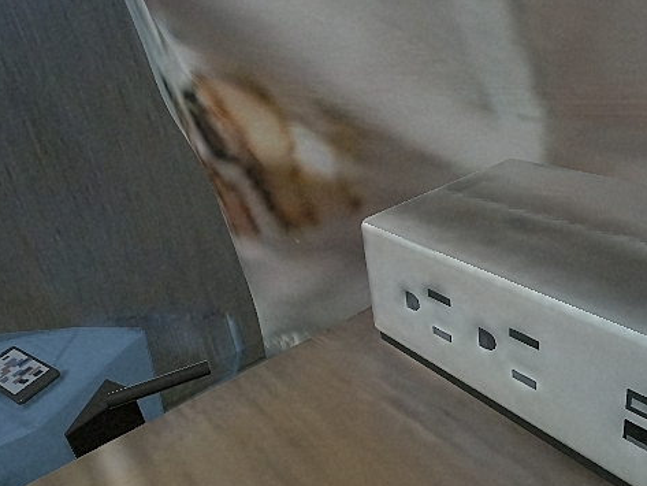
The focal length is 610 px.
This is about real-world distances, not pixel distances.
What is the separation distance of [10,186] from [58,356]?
46.2 cm

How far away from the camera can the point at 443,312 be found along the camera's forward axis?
0.176 meters

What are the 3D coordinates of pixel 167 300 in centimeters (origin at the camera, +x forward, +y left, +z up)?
(159.4, 41.4, -15.3)

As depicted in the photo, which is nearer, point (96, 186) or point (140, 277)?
point (96, 186)

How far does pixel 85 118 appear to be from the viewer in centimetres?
136.2

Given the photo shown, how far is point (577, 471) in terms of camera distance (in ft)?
0.497

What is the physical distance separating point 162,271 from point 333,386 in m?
1.431

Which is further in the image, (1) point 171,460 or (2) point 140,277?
(2) point 140,277

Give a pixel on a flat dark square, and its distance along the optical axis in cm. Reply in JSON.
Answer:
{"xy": [23, 385], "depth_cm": 97.2}

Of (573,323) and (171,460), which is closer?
(573,323)

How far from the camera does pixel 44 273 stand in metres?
1.395

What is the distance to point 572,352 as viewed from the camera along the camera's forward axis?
5.50 inches

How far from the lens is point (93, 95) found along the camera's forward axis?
1.359 m

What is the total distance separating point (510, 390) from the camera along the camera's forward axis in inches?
6.41

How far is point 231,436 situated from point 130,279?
1414 mm

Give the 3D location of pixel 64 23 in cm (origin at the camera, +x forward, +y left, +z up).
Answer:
(129.1, 54.7, 46.2)

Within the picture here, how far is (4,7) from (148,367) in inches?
30.65

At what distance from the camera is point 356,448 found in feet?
0.560
